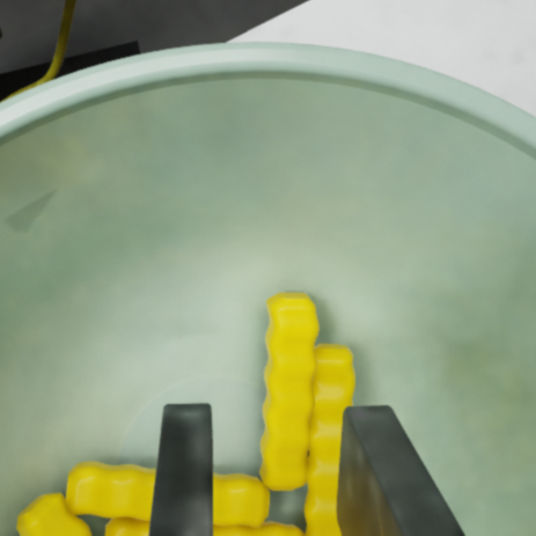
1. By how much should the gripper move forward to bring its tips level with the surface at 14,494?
1.6 inches
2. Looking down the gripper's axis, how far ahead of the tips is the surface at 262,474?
2.1 inches
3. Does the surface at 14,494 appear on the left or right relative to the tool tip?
Left
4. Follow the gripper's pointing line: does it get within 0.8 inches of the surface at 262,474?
No
